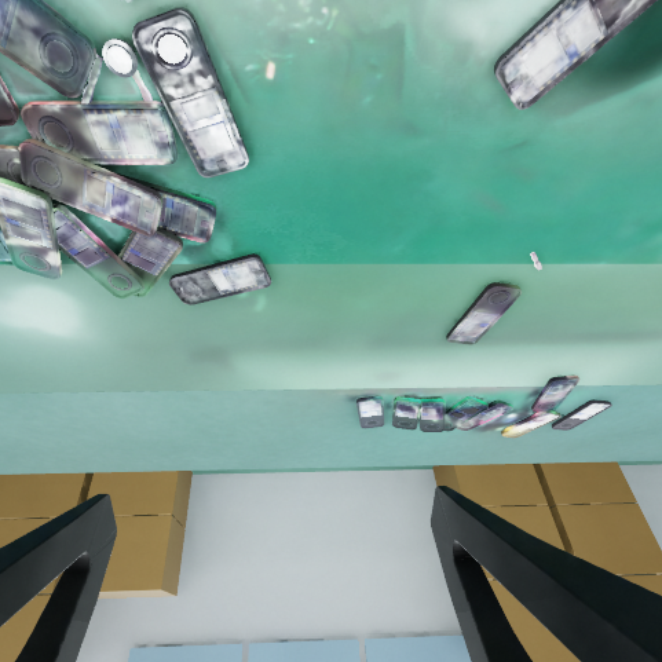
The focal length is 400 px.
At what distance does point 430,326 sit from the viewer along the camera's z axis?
56.5 centimetres

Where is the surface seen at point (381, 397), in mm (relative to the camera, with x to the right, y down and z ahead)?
(86, 119, 704)

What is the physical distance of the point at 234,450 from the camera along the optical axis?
2.799ft

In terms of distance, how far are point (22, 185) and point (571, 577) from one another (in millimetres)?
434

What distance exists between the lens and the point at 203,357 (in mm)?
578

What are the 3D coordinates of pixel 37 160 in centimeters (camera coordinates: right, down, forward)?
(-24.0, -13.8, 32.1)

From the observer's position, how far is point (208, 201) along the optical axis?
37.9 centimetres

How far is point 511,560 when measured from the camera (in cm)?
7.6

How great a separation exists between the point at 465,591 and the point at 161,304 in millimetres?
472

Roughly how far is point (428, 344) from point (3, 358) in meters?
0.616

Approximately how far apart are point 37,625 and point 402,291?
465 mm

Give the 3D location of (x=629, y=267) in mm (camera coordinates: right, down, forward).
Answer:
(348, -71, 507)

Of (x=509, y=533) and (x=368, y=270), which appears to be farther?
(x=368, y=270)

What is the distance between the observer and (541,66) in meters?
0.320

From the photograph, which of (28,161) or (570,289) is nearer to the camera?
(28,161)

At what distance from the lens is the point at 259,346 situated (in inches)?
22.38

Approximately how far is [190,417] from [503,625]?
0.707 metres

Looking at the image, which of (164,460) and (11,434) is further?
(164,460)

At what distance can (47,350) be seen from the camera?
53.7cm

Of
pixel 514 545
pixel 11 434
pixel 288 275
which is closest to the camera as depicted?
pixel 514 545

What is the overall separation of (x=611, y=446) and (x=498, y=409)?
0.421 meters

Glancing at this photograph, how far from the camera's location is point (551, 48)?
1.024 feet

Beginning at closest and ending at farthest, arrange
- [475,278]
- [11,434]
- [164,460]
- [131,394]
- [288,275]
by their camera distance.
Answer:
1. [288,275]
2. [475,278]
3. [131,394]
4. [11,434]
5. [164,460]
